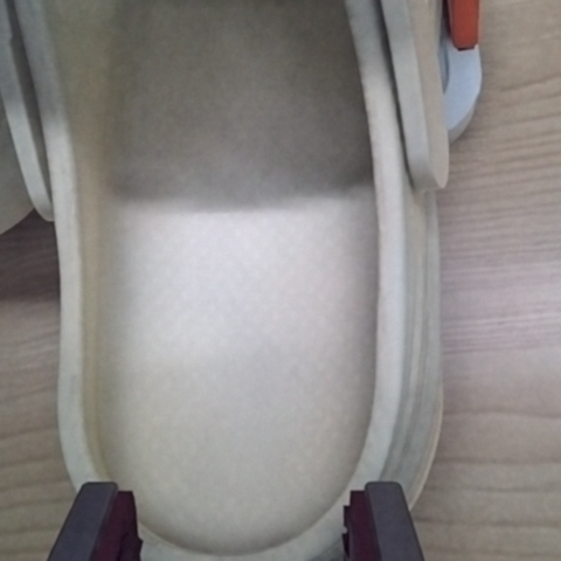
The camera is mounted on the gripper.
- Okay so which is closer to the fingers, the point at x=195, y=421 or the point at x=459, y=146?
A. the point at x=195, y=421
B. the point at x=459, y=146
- A
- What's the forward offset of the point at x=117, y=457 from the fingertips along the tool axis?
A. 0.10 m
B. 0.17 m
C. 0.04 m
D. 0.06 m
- C
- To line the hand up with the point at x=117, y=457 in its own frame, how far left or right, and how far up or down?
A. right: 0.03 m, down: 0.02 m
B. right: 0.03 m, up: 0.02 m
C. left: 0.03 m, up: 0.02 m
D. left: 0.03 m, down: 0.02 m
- D
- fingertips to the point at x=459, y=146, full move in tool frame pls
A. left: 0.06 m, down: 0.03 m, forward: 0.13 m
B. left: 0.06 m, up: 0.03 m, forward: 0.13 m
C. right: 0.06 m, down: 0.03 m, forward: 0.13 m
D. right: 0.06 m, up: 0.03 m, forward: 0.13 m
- D
